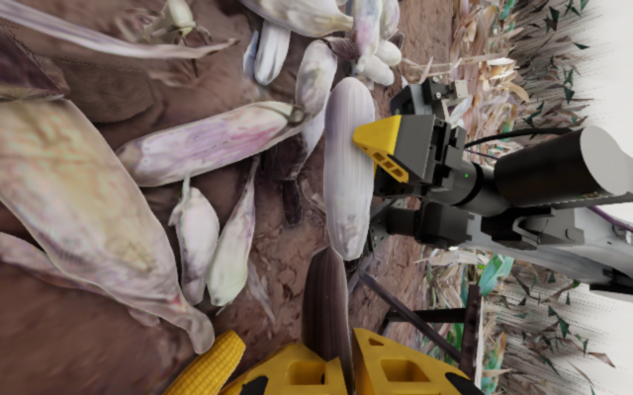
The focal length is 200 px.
the dark brown strip at (330, 284) distance to camera (metres): 0.063
the small white corn ear at (191, 212) distance to camera (metres): 0.210
the yellowish corn ear at (43, 138) distance to camera (metres): 0.111
the shucked cob at (204, 368) distance to camera (metres): 0.235
the point at (326, 122) distance to camera (metres): 0.200
the purple streaked corn ear at (239, 124) distance to camera (metres): 0.225
the white unshucked corn ear at (353, 178) z distance from camera (metres): 0.182
the point at (438, 231) range from camera (metres): 0.356
